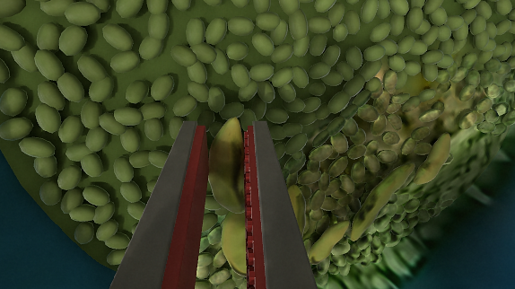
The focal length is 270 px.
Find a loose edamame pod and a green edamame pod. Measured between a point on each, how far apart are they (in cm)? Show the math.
Loose edamame pod: pixel (431, 167), depth ≈ 15.7 cm
Green edamame pod: pixel (378, 192), depth ≈ 15.0 cm
Difference in the image plane ≈ 3.7 cm
Depth difference = 15.7 − 15.0 = 0.7 cm
Distance = √(difference in the image plane² + depth difference²) = √(3.7² + 0.7²) = 3.8 cm
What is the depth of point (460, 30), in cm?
14.7
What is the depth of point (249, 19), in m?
0.116
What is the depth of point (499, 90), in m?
0.167
